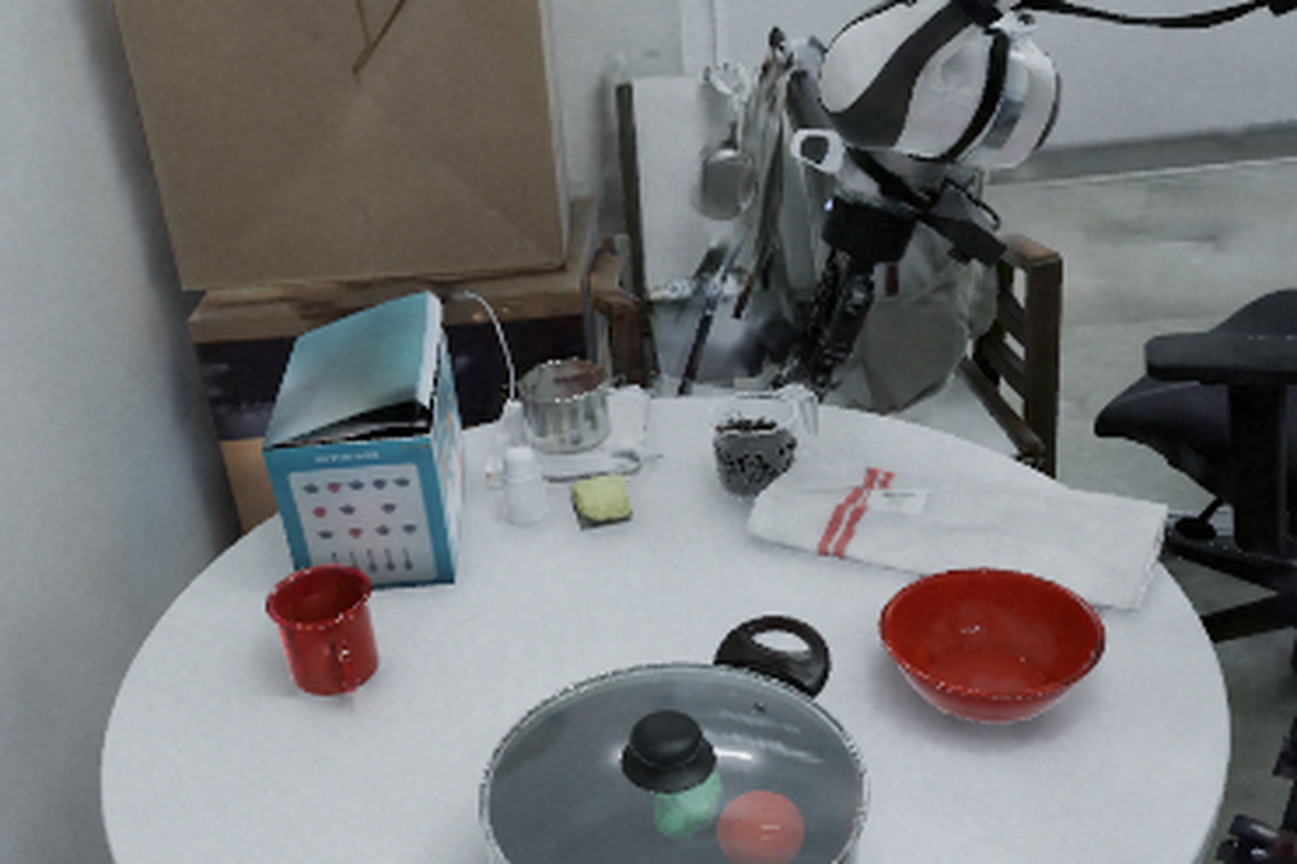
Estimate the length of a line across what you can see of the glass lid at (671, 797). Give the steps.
True span ≈ 24.6 cm
Endpoints: (479, 797), (870, 797)
Span in pixels = 870 − 479 = 391 px
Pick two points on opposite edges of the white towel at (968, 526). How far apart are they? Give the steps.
True span ≈ 33.5 cm
Endpoints: (762, 491), (1156, 558)
Span in pixels = √((1156 − 762)² + (558 − 491)²) = 400 px
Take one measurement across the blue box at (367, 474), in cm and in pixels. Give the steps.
True span ≈ 28.2 cm
Endpoints: (341, 318), (387, 590)
Span in pixels = √((387 − 341)² + (590 − 318)²) = 276 px
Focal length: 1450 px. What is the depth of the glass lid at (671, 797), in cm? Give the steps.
Depth = focal length × true span / span in pixels = 1450 × 24.6 / 391 = 91.2 cm
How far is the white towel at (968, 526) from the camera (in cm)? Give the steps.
Depth = focal length × true span / span in pixels = 1450 × 33.5 / 400 = 121.4 cm
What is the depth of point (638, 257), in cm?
201.7
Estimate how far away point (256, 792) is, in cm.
115.4
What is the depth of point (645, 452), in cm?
150.3
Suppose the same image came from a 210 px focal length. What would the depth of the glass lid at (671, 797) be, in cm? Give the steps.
Depth = focal length × true span / span in pixels = 210 × 24.6 / 391 = 13.2 cm
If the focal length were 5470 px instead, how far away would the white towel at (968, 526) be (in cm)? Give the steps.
Depth = focal length × true span / span in pixels = 5470 × 33.5 / 400 = 458.1 cm
